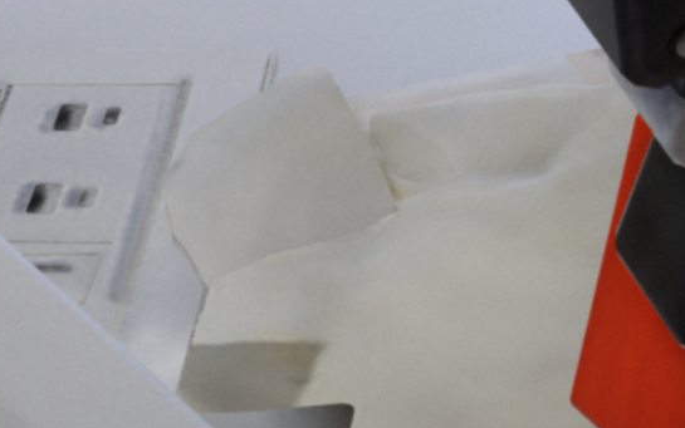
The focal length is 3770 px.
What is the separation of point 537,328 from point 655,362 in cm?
16.5

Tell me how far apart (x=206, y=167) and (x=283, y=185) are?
1.9 centimetres

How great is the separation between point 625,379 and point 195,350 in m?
0.186

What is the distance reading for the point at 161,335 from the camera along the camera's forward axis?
2.420ft

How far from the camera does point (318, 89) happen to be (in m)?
0.708

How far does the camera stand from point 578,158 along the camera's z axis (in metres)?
0.668

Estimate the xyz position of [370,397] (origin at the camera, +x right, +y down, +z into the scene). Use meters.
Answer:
(0.005, 0.030, 0.616)

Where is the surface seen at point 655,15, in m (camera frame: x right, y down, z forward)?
(0.033, -0.021, 0.400)

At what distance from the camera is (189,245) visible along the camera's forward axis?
0.676m

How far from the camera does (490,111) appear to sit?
69.6cm

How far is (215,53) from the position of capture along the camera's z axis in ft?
2.795

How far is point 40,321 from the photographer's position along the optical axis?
1.643 ft

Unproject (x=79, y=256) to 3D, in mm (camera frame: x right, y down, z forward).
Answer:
(-53, 9, 769)

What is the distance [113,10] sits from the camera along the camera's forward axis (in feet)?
2.882

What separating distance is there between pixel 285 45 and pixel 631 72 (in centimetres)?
45.5

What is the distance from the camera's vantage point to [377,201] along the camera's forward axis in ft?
2.216
